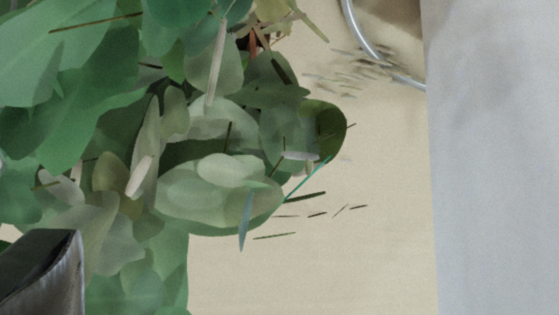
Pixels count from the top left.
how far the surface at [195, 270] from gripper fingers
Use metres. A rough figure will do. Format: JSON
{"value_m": 0.45}
